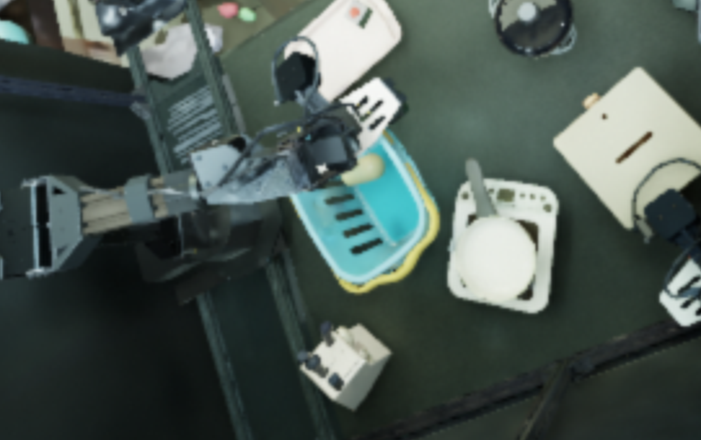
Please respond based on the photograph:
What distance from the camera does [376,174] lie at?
901 mm

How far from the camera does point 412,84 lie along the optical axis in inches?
35.10

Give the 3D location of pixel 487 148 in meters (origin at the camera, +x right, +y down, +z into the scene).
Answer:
(0.227, -0.116, 0.828)

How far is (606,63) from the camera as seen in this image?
2.336 ft

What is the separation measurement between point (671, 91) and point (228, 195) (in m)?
0.589

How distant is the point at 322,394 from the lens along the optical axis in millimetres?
1030

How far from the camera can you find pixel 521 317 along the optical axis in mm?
822

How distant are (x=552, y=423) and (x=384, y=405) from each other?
0.363 m

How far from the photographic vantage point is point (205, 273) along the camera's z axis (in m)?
1.131

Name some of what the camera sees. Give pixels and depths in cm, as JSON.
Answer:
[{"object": "white tray", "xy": [340, 58], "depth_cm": 96.4}, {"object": "dark pot lid", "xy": [541, 24], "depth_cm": 69.2}, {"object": "wooden box", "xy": [663, 128], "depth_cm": 59.0}, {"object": "beige frying pan", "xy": [492, 252], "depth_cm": 79.9}, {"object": "light blue basket", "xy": [409, 210], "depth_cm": 91.0}, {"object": "toy knife block", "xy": [347, 358], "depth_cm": 86.5}]

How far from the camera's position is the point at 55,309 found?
102.3 cm

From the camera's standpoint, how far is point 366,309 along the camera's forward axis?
97.2 centimetres

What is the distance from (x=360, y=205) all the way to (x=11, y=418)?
1.727ft

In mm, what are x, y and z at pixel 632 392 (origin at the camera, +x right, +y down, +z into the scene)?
(325, 190, 604)
